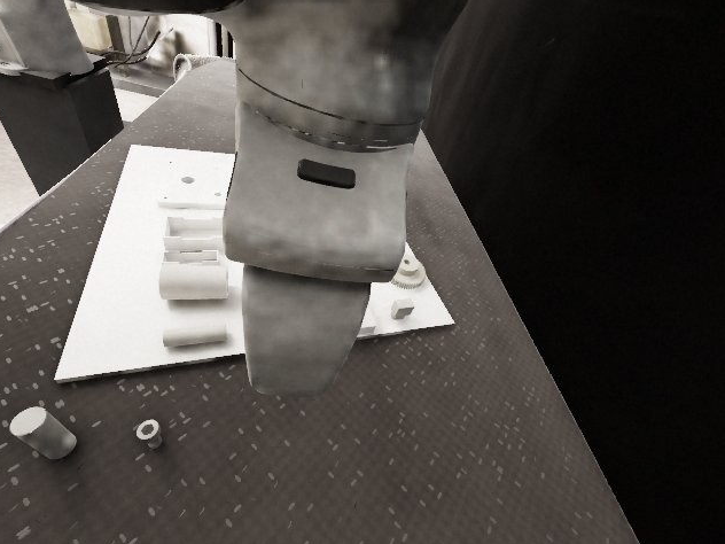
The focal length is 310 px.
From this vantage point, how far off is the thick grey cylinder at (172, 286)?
Maybe 11.4 in.
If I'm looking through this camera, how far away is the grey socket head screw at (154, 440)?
The camera is 8.4 in from the grey socket head screw at (154, 440).
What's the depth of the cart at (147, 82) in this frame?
I'd estimate 56.0 in.
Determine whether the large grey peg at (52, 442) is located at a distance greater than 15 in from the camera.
no
